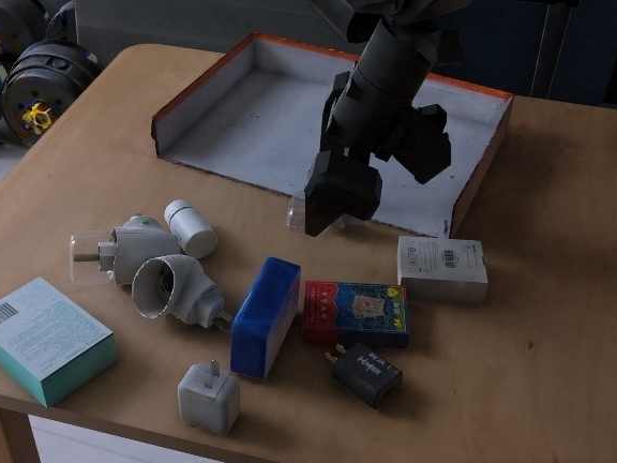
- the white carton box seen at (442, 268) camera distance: 759 mm
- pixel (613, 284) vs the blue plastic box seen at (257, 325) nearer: the blue plastic box seen at (257, 325)
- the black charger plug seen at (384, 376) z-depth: 664 mm
